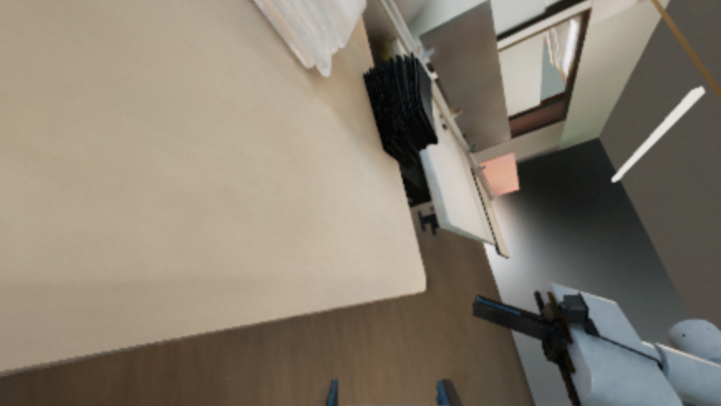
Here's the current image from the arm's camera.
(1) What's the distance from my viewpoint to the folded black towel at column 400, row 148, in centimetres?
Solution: Approximately 65.0 centimetres.
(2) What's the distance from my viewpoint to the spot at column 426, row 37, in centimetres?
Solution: Approximately 127.3 centimetres.
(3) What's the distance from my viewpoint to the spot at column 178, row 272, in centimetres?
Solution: Approximately 19.2 centimetres.
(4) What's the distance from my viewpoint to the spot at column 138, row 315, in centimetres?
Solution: Approximately 16.9 centimetres.
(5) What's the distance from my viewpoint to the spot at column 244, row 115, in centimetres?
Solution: Approximately 28.4 centimetres.
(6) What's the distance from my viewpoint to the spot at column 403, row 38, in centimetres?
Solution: Approximately 120.8 centimetres.
